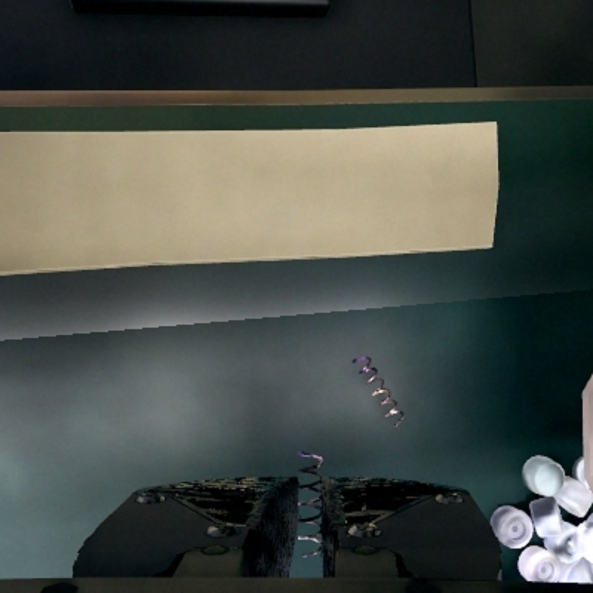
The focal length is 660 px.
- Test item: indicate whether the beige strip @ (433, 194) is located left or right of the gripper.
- right
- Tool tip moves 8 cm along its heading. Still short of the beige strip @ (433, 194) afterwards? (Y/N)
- N
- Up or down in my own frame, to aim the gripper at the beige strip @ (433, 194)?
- up
